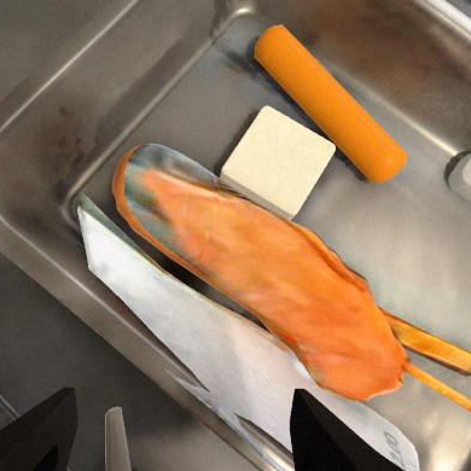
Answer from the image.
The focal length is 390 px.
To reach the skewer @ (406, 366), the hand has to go right.
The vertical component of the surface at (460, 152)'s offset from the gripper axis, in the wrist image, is 0.055 metres up.
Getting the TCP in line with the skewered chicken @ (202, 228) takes 0.004 metres to the right and 0.026 metres up.
